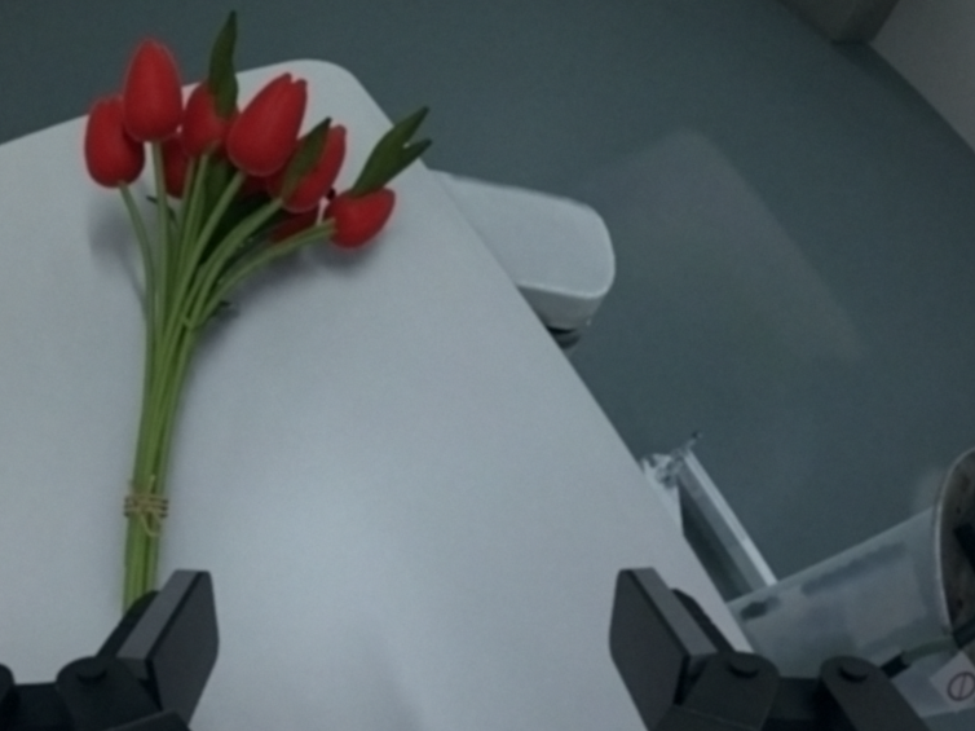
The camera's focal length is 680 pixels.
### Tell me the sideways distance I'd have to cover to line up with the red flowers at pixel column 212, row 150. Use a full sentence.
The arm's lateral step to align the jaws with the red flowers at pixel column 212, row 150 is 10 centimeters to the left.

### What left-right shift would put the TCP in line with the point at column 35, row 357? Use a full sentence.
Compared with the fingertips, the point at column 35, row 357 sits off to the side by 21 centimeters to the left.

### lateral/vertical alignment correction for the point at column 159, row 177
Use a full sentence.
Lining up the fingers on the point at column 159, row 177 means moving them 12 centimeters to the left and 12 centimeters up.

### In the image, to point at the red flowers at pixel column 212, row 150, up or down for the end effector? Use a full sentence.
In the gripper's camera frame, the direction toward the red flowers at pixel column 212, row 150 is up.

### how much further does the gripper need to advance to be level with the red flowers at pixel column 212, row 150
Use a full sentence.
To be level with the red flowers at pixel column 212, row 150, the gripper must still advance 21 centimeters.

